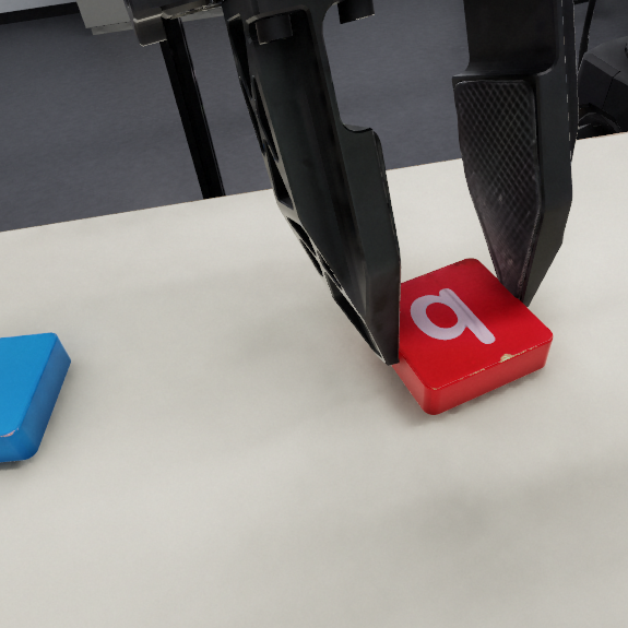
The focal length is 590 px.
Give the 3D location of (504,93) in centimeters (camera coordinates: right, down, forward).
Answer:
(3.7, -4.3, 11.4)

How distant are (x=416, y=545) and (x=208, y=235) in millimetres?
119

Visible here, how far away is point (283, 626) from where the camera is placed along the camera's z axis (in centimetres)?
9.9

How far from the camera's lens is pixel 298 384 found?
13.8 cm

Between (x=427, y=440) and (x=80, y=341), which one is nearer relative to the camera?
(x=427, y=440)

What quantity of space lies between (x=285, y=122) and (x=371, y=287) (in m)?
0.033

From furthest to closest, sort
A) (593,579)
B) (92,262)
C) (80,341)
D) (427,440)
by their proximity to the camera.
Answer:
(92,262) > (80,341) > (427,440) > (593,579)

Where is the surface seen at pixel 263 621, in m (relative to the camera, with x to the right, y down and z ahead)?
(-0.009, 0.052, 0.100)

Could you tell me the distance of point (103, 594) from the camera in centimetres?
10.7

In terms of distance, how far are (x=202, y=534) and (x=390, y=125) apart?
1979 millimetres

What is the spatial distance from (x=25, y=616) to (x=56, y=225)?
13.7 centimetres

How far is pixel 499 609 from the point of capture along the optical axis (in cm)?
9.7

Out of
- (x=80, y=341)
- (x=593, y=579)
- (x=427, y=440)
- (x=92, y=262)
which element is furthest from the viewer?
(x=92, y=262)

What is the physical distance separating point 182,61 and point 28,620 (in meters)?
1.013

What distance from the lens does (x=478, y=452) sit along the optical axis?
4.69 inches

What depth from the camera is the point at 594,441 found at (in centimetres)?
11.8

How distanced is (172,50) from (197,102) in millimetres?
89

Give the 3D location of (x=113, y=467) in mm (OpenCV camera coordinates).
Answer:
(-43, 33, 127)

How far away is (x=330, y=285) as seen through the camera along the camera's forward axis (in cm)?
12.7

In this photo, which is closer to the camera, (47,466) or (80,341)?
(47,466)

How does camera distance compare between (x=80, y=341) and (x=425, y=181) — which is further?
(x=425, y=181)

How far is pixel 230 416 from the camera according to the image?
13.4 cm

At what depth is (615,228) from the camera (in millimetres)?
168
